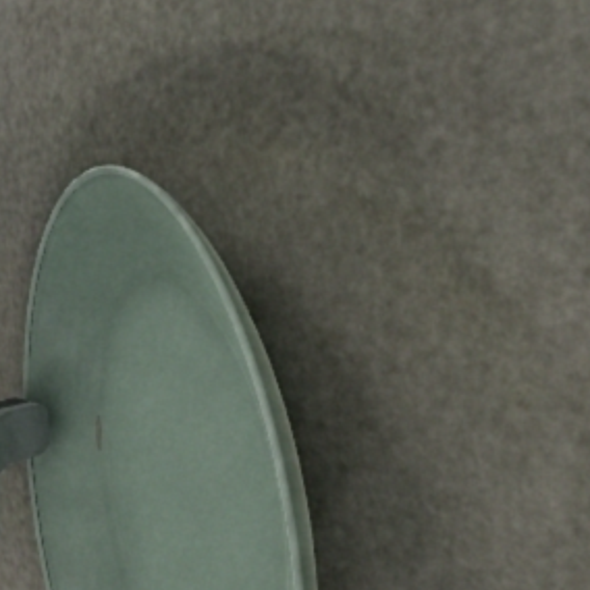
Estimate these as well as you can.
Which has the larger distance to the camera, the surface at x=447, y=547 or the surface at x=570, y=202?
The surface at x=447, y=547
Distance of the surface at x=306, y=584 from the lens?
16.4 cm
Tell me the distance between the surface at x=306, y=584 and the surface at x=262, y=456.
4.4 cm
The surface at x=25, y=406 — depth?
29.9 cm
